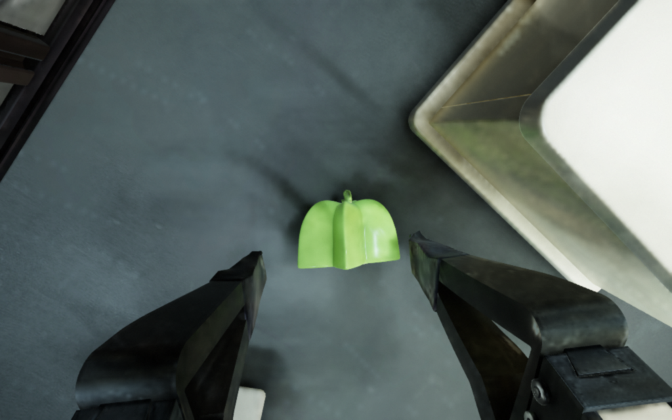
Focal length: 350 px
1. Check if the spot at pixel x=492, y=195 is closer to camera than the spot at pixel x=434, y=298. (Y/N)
N
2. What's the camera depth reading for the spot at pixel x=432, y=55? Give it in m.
0.173
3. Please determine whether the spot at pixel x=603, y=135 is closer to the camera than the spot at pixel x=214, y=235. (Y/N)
Y
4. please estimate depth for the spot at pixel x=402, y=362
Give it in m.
0.213
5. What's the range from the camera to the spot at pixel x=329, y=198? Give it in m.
0.186
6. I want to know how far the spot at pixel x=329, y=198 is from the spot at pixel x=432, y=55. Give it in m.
0.088
